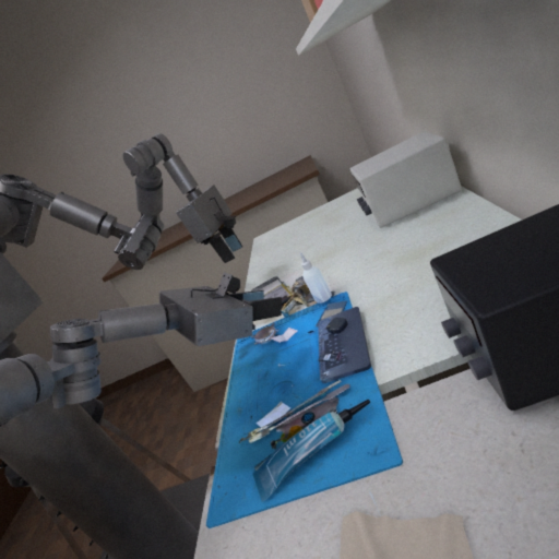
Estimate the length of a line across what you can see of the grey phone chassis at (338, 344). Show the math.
Real size ≈ 8.0 cm
Edges: (318, 349), (366, 339)
Size in pixels = √((366 - 318)² + (349 - 339)²) = 49 px
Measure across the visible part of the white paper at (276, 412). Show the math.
Real size ≈ 4.8 cm
Edges: (260, 426), (286, 405)
Size in pixels = √((286 - 260)² + (426 - 405)²) = 33 px
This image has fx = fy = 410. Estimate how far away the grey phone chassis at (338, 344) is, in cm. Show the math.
Distance from the camera = focal length · real size / size in pixels = 410 · 8.0 / 49 = 66.9 cm
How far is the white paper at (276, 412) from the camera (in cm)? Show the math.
Distance from the camera = focal length · real size / size in pixels = 410 · 4.8 / 33 = 59.6 cm
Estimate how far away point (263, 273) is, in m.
1.08
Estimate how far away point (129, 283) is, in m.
2.19
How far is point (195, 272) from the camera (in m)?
2.17
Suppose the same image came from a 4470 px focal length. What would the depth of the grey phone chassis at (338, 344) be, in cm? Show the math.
Distance from the camera = focal length · real size / size in pixels = 4470 · 8.0 / 49 = 729.8 cm
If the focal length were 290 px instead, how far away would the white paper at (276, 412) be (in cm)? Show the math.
Distance from the camera = focal length · real size / size in pixels = 290 · 4.8 / 33 = 42.2 cm
